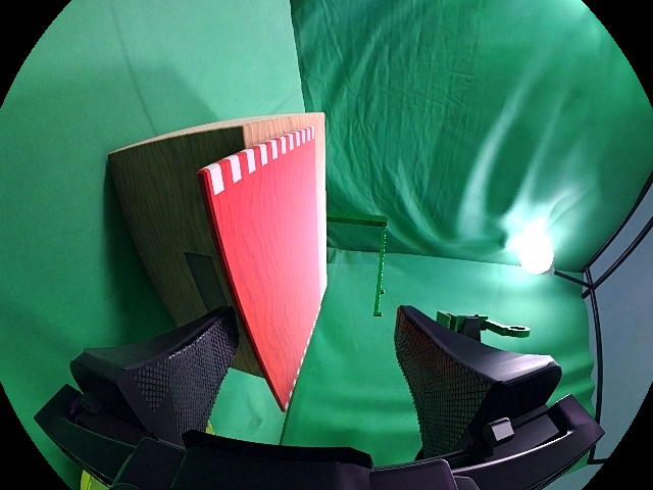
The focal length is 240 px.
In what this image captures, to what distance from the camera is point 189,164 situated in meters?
0.094

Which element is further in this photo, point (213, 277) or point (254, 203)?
point (213, 277)

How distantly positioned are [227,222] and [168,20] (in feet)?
0.644

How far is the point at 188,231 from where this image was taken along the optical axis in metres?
0.116

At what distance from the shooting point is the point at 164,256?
133 millimetres

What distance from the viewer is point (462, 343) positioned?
6.3cm

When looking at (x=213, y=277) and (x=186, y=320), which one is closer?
(x=213, y=277)

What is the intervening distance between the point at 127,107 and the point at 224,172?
12.8 centimetres

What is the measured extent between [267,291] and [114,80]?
16.9cm

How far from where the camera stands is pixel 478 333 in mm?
264

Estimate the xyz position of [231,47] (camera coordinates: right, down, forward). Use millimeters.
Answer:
(-105, -218, 192)

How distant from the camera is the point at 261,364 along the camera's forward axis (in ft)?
0.372

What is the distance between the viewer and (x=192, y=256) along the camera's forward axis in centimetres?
12.5

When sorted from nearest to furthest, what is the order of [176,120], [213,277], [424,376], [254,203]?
[424,376] < [254,203] < [213,277] < [176,120]

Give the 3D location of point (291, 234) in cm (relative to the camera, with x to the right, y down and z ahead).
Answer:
(-2.0, -0.6, 13.9)

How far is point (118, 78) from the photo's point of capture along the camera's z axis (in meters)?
0.090

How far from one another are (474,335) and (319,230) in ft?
0.801
